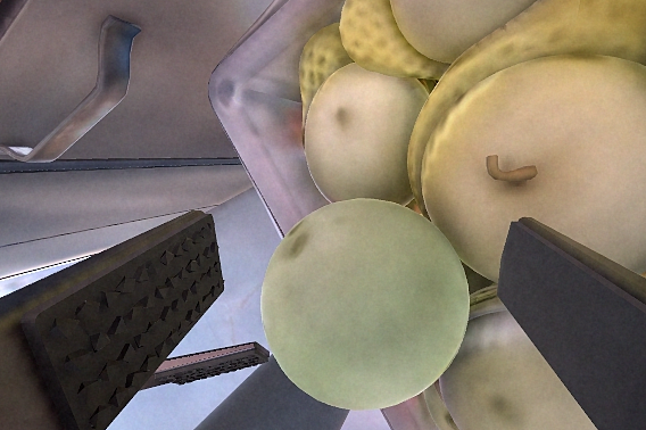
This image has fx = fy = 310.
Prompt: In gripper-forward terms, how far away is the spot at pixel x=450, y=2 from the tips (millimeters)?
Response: Approximately 62 mm.

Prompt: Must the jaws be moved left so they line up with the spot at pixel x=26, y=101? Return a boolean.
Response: True

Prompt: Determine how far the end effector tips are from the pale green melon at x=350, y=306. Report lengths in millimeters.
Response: The pale green melon at x=350, y=306 is 24 mm away.

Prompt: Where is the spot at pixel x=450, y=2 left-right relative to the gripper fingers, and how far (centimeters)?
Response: Approximately 3.4 cm to the right.

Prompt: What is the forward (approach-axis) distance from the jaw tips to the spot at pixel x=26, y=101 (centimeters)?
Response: 21.7 cm.

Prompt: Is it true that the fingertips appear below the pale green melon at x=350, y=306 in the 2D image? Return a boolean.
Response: False.

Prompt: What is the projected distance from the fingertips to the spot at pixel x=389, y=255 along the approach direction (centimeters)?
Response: Around 2.0 cm forward.

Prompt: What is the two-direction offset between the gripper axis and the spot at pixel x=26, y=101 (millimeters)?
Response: It's 303 mm to the left and 54 mm up in the gripper's frame.

